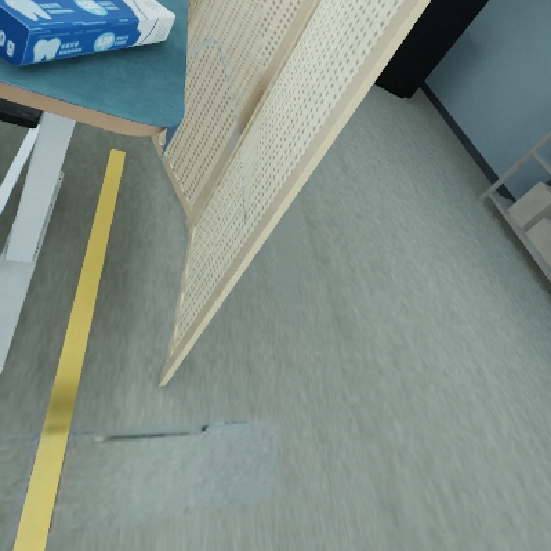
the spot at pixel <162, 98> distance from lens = 490 mm
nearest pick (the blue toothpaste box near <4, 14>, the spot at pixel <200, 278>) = the blue toothpaste box near <4, 14>
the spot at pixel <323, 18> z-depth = 748 mm
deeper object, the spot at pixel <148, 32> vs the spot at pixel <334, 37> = the spot at pixel <334, 37>
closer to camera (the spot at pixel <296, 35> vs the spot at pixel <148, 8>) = the spot at pixel <148, 8>
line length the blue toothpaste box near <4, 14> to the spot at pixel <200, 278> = 729 mm
